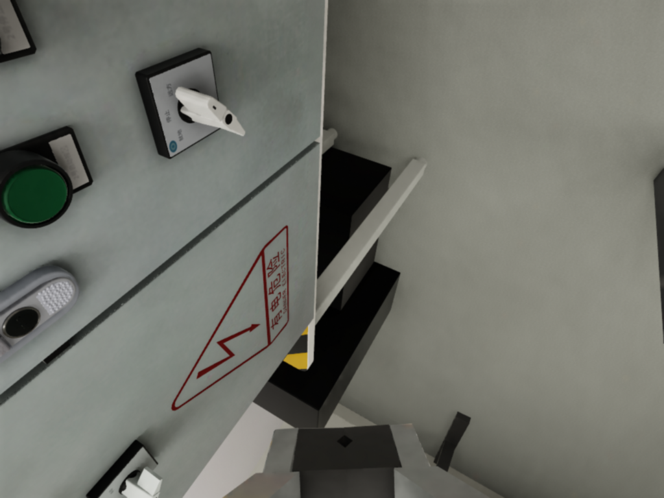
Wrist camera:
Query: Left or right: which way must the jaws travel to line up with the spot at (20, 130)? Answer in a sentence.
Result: Measured against the claw, the spot at (20, 130) lies left.
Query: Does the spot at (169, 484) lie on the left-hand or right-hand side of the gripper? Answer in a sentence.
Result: Aligning the TCP with the spot at (169, 484) requires a shift to the left.
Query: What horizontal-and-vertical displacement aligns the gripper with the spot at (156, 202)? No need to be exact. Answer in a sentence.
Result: Along its own axes, the gripper should go toward the spot at (156, 202) by 11 cm left and 6 cm up.
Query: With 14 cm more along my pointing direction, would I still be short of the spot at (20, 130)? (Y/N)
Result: N
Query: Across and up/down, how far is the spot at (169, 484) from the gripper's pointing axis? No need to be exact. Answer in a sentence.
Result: The alignment correction needed for the spot at (169, 484) in the tool frame is 17 cm left and 22 cm down.
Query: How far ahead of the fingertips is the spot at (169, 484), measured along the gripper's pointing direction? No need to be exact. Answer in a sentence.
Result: In the gripper's forward direction, the gap from the tips to the spot at (169, 484) measures 32 cm.
